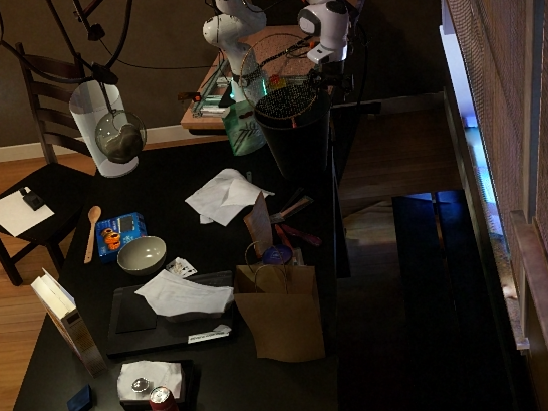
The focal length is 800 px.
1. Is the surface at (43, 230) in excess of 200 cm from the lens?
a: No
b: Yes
b
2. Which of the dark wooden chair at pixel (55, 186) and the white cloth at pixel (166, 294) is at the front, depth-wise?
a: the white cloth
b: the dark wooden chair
a
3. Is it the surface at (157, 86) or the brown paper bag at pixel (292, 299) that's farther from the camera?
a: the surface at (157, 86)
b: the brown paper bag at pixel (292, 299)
a
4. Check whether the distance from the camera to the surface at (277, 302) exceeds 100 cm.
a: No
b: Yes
b
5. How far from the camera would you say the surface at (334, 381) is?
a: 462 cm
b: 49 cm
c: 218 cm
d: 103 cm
c
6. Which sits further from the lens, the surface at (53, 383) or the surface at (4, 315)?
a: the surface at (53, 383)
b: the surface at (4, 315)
b
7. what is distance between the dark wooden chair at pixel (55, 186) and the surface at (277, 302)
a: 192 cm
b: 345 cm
a
